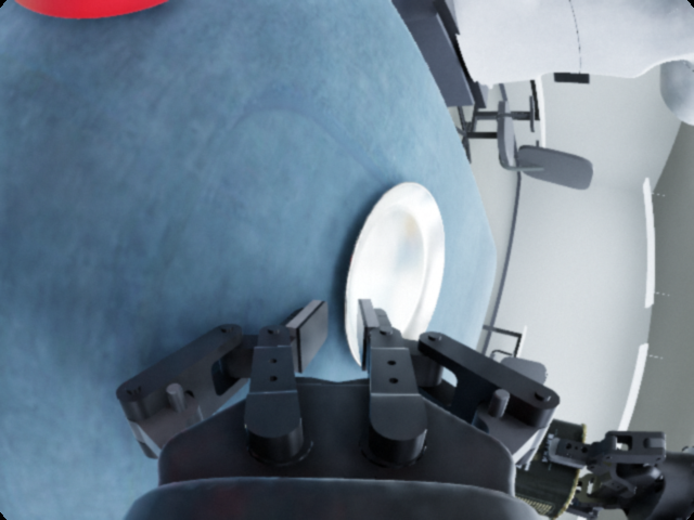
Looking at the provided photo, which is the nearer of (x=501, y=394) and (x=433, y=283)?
(x=501, y=394)

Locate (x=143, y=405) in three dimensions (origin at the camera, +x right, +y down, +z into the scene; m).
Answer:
(-0.056, 0.040, 0.061)

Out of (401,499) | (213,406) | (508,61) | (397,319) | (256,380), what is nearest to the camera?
(401,499)

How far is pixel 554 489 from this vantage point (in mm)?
141

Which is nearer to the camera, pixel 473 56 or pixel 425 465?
pixel 425 465

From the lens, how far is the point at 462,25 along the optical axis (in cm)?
23.8

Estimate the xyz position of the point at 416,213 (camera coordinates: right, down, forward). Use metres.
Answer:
(0.055, -0.036, 0.225)

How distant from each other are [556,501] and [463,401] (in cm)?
19.6

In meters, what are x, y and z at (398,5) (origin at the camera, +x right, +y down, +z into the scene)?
(0.067, -0.330, 0.280)

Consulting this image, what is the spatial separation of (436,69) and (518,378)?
35.8 centimetres

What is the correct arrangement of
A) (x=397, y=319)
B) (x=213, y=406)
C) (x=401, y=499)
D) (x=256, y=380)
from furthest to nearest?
(x=397, y=319)
(x=213, y=406)
(x=256, y=380)
(x=401, y=499)

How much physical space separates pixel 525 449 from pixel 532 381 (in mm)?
22

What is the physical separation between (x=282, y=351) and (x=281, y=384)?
0.02 metres

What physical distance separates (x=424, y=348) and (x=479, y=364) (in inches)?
0.88

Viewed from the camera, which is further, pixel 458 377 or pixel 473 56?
pixel 473 56

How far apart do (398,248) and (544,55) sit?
0.29 metres

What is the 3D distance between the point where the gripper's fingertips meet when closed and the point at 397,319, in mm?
91

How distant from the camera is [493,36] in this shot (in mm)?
231

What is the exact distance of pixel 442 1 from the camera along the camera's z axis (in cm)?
21.2

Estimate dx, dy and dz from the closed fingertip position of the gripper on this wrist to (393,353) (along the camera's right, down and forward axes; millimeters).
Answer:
(18, -3, -64)

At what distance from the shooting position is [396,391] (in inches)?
2.67

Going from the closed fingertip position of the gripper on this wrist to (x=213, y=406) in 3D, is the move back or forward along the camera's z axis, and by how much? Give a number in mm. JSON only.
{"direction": "back", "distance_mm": 60}

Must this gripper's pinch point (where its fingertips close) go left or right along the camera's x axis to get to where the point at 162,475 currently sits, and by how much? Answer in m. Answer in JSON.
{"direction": "left", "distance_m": 0.035}

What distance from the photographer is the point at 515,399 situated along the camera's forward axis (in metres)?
0.07

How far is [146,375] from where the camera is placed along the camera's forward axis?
0.235 feet

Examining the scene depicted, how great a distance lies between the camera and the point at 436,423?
6.3 cm

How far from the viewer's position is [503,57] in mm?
249
